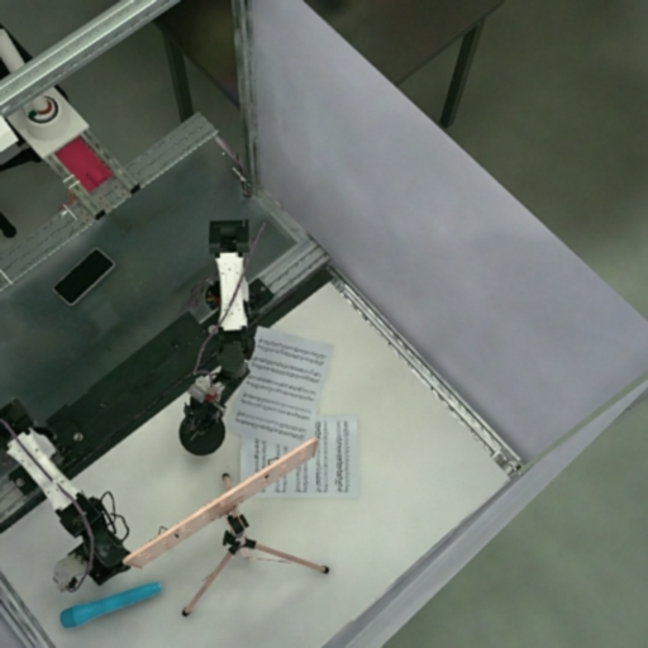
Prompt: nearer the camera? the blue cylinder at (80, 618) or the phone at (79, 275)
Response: The blue cylinder

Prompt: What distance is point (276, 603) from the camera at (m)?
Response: 2.22 meters

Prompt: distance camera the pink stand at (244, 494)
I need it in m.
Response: 1.77 meters

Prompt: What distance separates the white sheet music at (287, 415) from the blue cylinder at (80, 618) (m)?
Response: 0.69 meters

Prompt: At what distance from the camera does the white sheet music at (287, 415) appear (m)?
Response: 2.38 meters

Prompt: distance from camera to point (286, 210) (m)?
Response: 2.58 meters

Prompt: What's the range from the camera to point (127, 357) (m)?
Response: 2.41 meters

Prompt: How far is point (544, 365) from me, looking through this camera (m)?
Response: 1.92 meters

